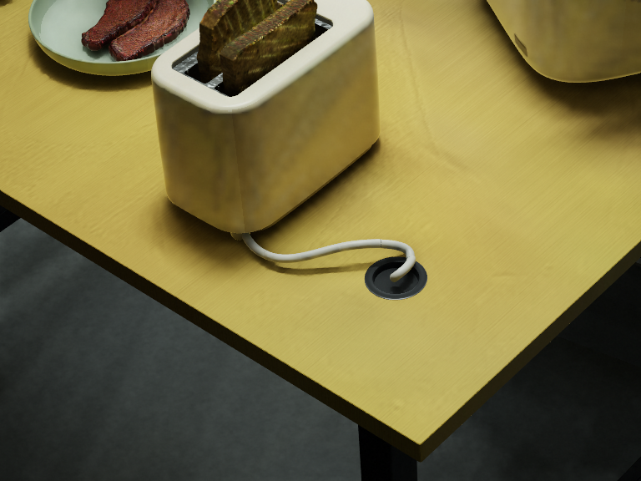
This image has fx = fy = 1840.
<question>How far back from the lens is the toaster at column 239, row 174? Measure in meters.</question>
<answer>I'd estimate 1.73 metres.</answer>
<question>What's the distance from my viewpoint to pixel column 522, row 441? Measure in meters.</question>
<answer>2.55 metres from the camera.</answer>
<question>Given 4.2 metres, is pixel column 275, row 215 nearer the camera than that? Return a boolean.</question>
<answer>true</answer>
